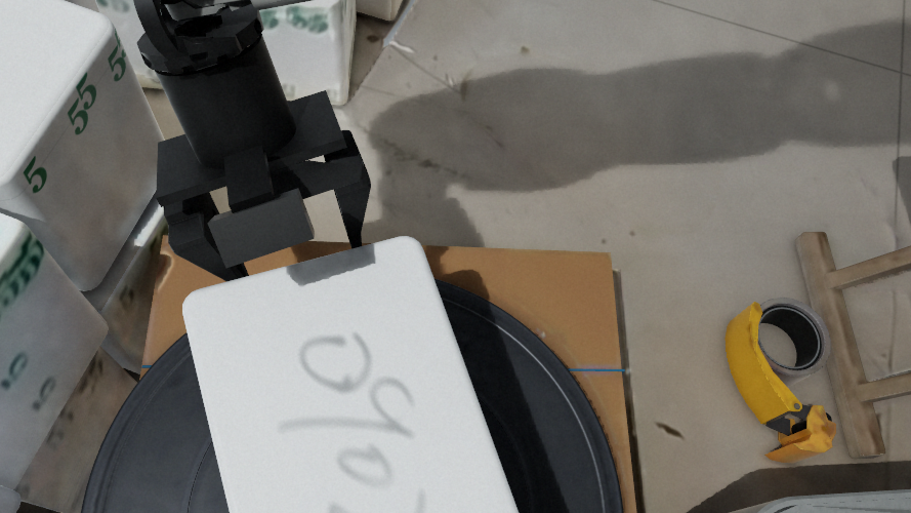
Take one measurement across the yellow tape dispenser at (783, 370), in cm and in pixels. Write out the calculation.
Physical span ≈ 16.9 cm
Endpoints: (766, 300), (806, 458)
Span in pixels = sqrt((806 - 766)^2 + (458 - 300)^2) = 163 px
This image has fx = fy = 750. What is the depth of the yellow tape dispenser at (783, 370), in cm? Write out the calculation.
Depth = focal length * physical span / span in pixels = 750 * 16.9 / 163 = 77.8 cm
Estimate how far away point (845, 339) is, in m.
0.844
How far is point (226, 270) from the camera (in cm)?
43.9
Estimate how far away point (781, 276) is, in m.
0.891
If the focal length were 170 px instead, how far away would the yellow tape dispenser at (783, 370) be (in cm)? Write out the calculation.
Depth = focal length * physical span / span in pixels = 170 * 16.9 / 163 = 17.6 cm
